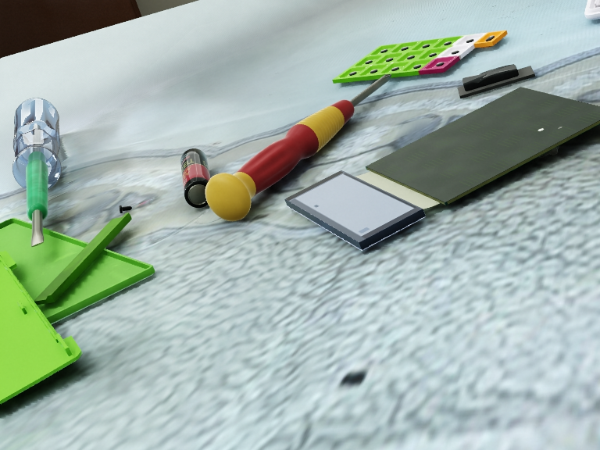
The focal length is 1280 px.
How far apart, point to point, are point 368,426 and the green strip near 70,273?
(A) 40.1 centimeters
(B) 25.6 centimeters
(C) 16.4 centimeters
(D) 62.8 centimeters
C
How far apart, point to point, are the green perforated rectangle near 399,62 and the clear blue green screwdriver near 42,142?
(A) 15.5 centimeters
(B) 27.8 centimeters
A
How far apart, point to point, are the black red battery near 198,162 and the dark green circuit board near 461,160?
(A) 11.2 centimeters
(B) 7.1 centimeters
A
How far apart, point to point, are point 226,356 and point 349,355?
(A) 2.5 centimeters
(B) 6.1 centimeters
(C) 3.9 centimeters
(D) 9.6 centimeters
C
